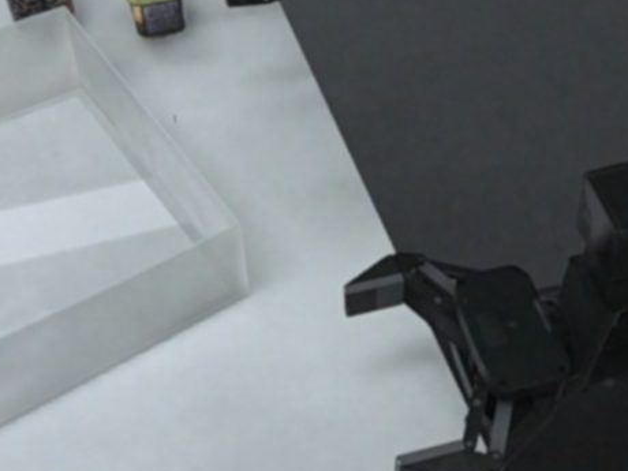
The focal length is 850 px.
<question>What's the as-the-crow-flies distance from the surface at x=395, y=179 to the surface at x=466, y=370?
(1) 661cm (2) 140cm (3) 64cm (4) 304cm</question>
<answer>2</answer>
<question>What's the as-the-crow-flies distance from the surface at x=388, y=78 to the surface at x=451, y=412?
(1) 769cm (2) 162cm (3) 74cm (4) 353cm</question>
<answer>2</answer>
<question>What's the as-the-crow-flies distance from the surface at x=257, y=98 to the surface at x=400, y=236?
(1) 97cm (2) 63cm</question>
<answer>1</answer>
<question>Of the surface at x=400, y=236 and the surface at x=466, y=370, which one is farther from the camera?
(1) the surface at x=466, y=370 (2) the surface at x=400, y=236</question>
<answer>2</answer>
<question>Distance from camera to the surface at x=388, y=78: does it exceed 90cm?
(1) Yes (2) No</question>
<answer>1</answer>
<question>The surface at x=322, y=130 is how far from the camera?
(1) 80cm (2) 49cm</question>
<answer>1</answer>
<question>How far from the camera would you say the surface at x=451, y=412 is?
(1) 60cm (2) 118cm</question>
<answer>1</answer>
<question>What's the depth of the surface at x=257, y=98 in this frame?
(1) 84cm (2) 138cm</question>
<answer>1</answer>
